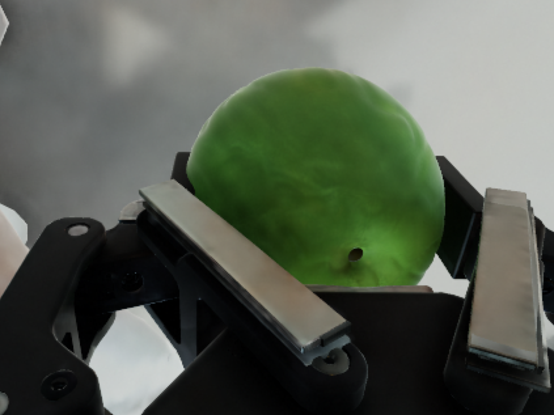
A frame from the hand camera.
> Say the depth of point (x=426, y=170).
around 13.2 cm
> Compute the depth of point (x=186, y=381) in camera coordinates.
around 8.1 cm
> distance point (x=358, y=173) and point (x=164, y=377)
around 10.7 cm
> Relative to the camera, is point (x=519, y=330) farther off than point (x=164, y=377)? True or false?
false
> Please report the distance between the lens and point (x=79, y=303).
around 11.5 cm
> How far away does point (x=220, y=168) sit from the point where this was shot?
around 12.9 cm
